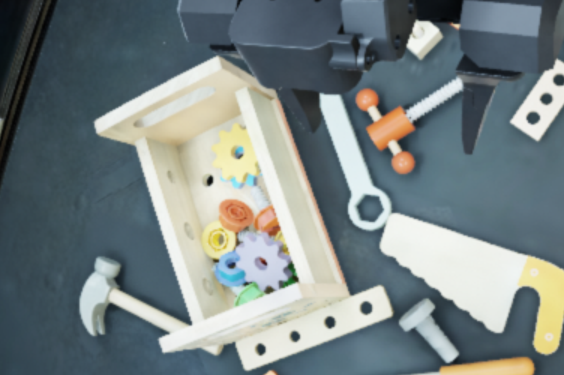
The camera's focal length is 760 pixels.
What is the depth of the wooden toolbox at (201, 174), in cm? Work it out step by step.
Actual span ≈ 21.6 cm
Endpoints: (168, 81), (259, 331)
Span in the image = √((259 − 168)² + (331 − 81)²) = 266 px
Distance = focal length × actual span ÷ span in the image = 760 × 21.6 ÷ 266 = 61.7 cm
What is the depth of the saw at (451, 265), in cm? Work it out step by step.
Actual span ≈ 17.2 cm
Endpoints: (382, 234), (563, 316)
Span in the image = √((563 − 382)² + (316 − 234)²) = 199 px
Distance = focal length × actual span ÷ span in the image = 760 × 17.2 ÷ 199 = 65.7 cm
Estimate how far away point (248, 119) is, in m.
0.63
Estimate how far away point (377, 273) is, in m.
0.68
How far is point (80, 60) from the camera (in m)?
0.75
